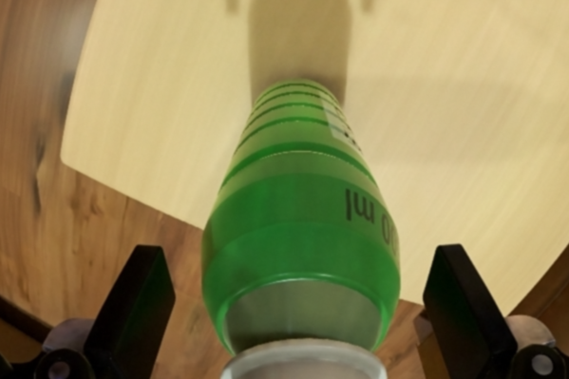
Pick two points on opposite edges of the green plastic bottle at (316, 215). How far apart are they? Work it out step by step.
Physical size ≈ 5.1 cm
Edge pixels: (208, 219), (390, 213)
Size in the image = sqrt((390 - 208)^2 + (219 - 213)^2) = 182 px
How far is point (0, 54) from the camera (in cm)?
63.2
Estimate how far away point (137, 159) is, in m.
0.25
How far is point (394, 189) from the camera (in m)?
0.26
